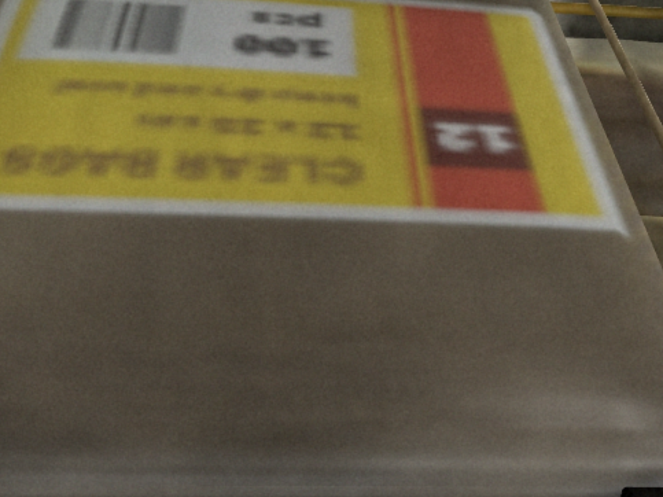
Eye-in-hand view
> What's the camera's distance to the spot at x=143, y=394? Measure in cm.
about 8.6 cm
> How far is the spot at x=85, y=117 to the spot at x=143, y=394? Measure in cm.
about 4.9 cm
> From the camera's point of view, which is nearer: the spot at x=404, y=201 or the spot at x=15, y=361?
the spot at x=15, y=361
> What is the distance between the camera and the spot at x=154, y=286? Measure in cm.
about 9.7 cm
